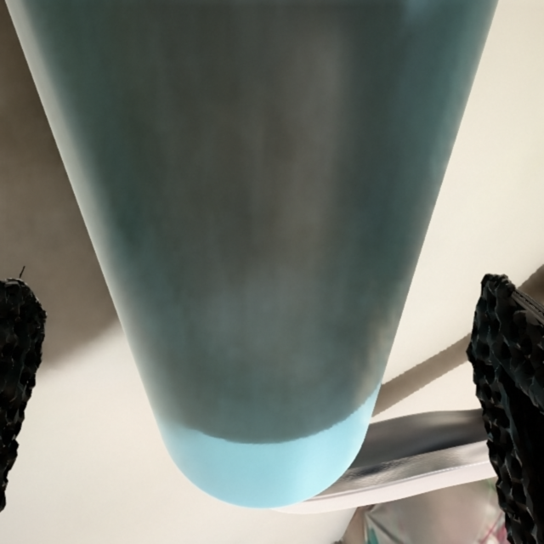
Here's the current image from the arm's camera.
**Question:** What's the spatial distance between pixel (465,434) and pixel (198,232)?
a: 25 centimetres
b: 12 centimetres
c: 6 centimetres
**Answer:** a

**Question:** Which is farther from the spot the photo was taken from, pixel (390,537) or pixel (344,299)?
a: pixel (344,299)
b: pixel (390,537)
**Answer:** b

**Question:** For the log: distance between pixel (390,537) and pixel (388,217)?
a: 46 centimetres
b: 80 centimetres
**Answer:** a

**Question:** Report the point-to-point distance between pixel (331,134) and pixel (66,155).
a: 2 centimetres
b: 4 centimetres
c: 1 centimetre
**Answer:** b

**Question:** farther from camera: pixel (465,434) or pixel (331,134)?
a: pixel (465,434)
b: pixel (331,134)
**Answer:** a

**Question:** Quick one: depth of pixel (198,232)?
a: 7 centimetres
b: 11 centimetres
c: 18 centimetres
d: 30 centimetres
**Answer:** a

